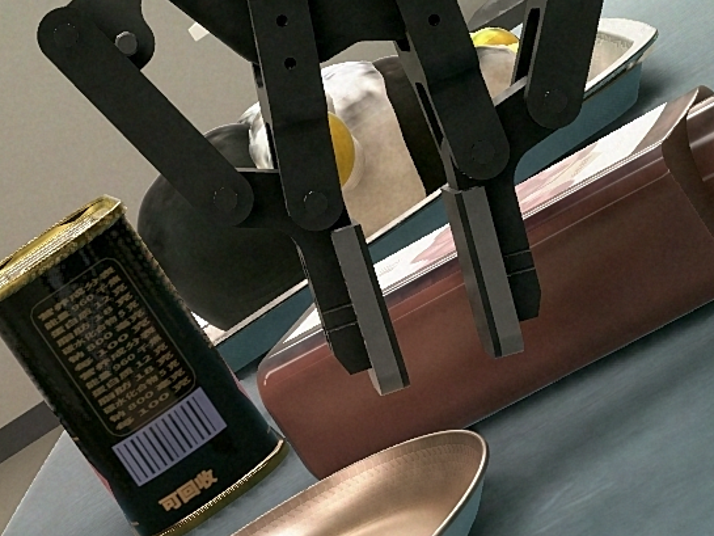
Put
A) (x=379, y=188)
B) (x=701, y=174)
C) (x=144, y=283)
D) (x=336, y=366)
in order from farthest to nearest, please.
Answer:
(x=379, y=188), (x=144, y=283), (x=336, y=366), (x=701, y=174)

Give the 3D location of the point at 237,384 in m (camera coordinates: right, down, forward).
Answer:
(-0.035, 0.035, 0.733)

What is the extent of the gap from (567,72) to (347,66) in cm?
44.3

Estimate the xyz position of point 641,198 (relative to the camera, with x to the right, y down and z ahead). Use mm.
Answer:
(67, -16, 585)

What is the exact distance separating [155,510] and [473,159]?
9.22 inches

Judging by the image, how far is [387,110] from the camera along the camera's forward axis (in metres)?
0.943

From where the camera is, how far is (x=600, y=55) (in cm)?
100.7

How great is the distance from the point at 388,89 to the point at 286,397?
1.076 feet

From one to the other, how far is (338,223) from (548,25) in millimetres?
61

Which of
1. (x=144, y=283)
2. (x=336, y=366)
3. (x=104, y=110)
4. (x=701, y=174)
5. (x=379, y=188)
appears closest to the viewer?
(x=104, y=110)

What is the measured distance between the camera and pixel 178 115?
1.700ft

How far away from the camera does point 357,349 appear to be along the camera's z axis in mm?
532

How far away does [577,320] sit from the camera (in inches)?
23.70

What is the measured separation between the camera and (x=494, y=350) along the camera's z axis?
1.746 feet

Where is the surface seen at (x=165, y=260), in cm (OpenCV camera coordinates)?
(-7.4, -0.3, 95.0)

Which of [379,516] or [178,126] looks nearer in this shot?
[178,126]

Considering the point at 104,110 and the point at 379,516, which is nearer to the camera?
the point at 104,110

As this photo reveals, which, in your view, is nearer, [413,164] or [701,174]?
[701,174]

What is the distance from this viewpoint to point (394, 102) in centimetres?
94.4

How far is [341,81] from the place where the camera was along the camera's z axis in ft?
3.135

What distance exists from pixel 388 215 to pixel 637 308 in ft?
1.195

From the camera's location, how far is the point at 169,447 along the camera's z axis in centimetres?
71.8
